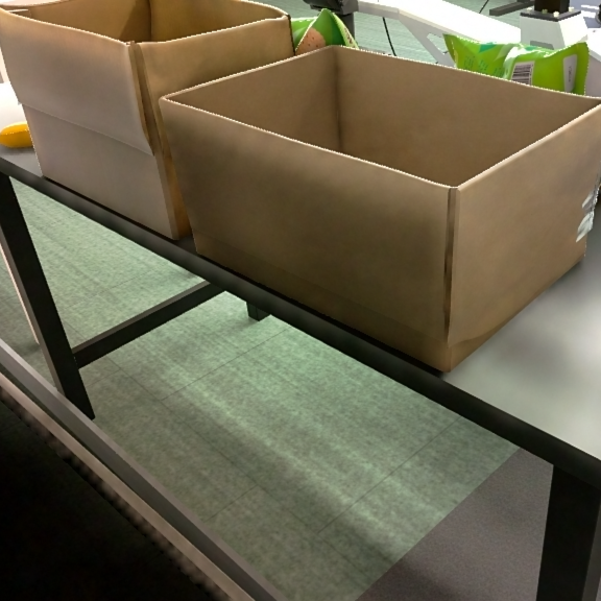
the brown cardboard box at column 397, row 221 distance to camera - 45.9 cm
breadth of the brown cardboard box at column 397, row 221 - 35.5 cm
